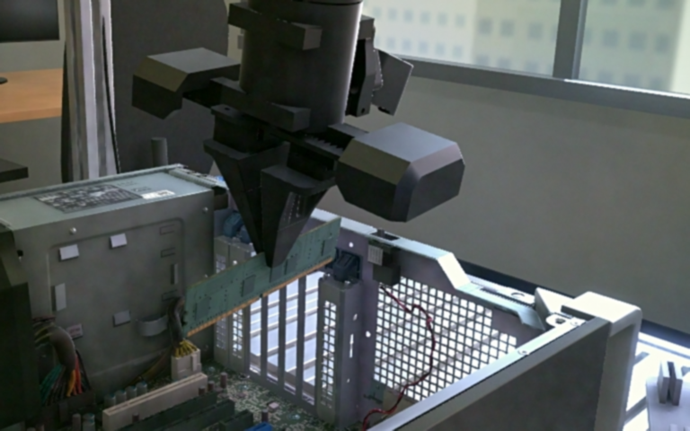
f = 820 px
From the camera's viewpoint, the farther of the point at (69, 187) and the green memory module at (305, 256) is the point at (69, 187).
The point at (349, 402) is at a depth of 59.7 cm.
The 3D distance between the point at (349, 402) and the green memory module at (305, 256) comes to 14.9 cm.
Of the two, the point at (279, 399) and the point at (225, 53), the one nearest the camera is the point at (279, 399).
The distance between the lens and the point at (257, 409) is 61.2 cm.
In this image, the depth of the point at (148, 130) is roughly 197.9 cm.
